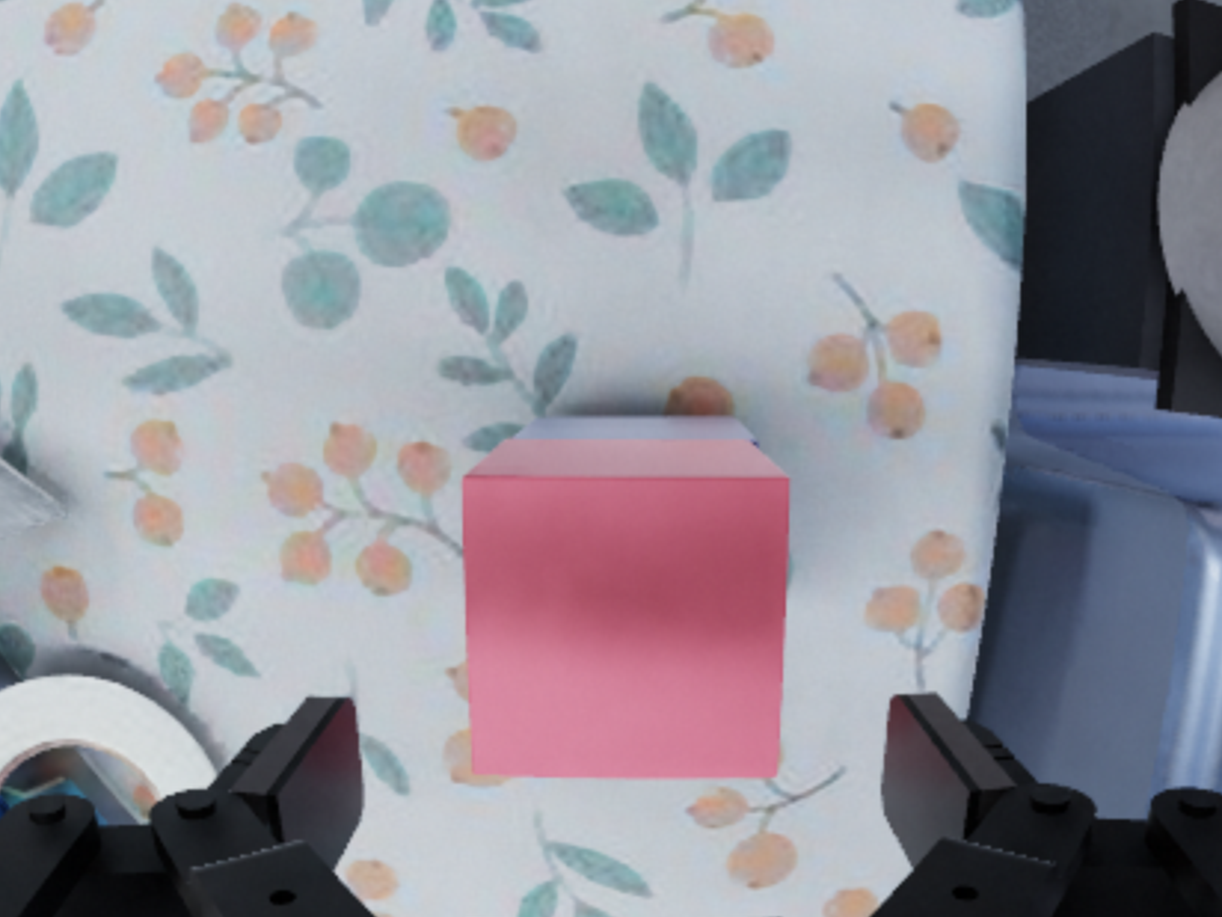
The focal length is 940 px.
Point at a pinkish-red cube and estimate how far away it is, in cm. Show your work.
Pixel: (642, 642)
Opposite edges: (465, 609), (785, 609)
Apparent size = 785 − 465 = 320 px
Physical size ≈ 6.9 cm
Depth = focal length × physical size / apparent size = 940 × 6.9 / 320 = 20.3 cm
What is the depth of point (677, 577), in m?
0.199
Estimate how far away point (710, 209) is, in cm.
32.7
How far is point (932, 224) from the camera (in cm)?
32.6
